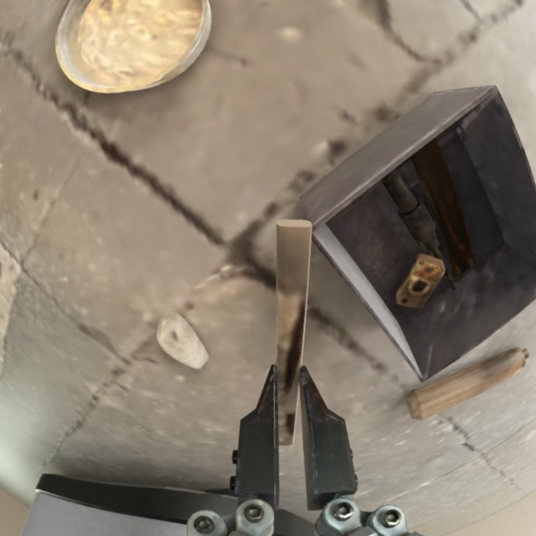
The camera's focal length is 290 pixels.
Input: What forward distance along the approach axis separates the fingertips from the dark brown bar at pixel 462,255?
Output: About 0.065 metres
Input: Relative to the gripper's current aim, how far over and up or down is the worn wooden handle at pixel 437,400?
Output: 0.148 metres right / 0.119 metres down
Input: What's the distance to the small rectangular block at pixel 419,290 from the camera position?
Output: About 0.175 metres
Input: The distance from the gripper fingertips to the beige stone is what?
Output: About 0.108 metres
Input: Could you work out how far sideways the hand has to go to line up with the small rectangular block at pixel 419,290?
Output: 0.090 metres right
